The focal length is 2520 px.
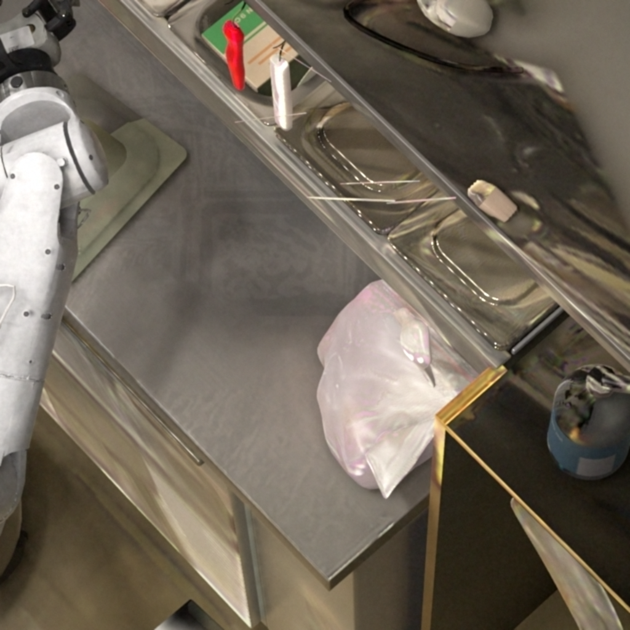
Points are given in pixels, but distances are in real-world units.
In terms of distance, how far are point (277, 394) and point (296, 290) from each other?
0.407 ft

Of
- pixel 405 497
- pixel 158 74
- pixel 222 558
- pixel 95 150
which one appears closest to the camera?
pixel 95 150

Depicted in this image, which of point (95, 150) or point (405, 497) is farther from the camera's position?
point (405, 497)

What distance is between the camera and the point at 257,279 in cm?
277.5

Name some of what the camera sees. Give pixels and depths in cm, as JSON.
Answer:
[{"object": "red rod", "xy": [235, 42], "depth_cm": 239.1}, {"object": "small pinkish-beige block", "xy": [490, 197], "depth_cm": 221.9}, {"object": "white cylinder", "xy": [279, 77], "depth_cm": 236.0}]

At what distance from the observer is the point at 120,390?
299.9 cm

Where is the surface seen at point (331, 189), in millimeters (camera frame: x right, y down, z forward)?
(16, -127, 2544)

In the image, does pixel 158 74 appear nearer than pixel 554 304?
No

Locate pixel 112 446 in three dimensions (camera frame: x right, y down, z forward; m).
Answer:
(-0.267, 0.174, 3.315)

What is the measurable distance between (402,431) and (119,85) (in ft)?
1.821

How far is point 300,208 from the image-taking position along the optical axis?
280.7 centimetres

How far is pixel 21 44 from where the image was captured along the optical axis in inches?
96.39

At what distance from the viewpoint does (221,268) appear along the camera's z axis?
278.1cm

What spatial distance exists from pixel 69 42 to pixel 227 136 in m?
0.221

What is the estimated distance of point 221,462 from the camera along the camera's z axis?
2.692 metres

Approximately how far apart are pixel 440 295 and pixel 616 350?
348 mm

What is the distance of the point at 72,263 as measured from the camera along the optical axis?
2.396 meters

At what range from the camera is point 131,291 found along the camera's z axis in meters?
2.772
